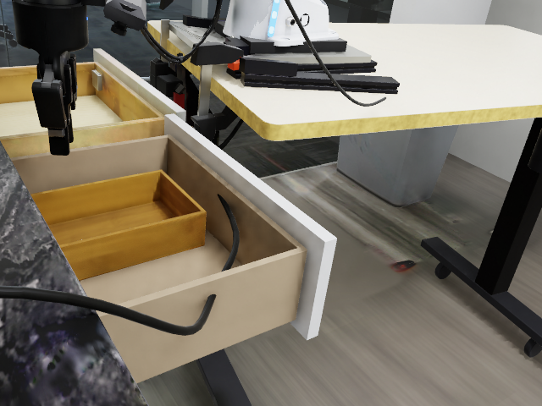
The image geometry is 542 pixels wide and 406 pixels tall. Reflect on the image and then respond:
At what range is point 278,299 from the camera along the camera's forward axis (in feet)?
2.152

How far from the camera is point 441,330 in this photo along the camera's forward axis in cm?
180.3

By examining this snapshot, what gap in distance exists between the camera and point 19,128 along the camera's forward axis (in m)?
1.032

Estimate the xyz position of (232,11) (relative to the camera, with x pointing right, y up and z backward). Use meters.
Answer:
(-0.070, 0.350, -0.962)

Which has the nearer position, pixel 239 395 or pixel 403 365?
pixel 239 395

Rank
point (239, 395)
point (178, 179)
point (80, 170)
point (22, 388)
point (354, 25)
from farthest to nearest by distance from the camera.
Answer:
point (354, 25)
point (239, 395)
point (178, 179)
point (80, 170)
point (22, 388)

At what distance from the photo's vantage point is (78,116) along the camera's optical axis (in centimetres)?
112.3

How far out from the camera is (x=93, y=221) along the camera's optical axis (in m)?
0.825

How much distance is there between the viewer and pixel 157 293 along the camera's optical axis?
1.784 ft

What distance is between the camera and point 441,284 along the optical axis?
6.671 ft

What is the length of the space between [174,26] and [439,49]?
2.138ft

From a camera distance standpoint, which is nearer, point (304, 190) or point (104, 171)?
point (104, 171)

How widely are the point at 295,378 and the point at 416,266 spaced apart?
81.4cm

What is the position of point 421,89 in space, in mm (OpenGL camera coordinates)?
(274, 208, -968)

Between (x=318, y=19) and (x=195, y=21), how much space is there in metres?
0.255

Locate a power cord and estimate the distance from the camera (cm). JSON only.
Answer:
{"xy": [204, 316], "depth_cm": 53.5}

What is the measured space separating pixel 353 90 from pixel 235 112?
8.50 inches

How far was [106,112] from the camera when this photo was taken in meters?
1.162
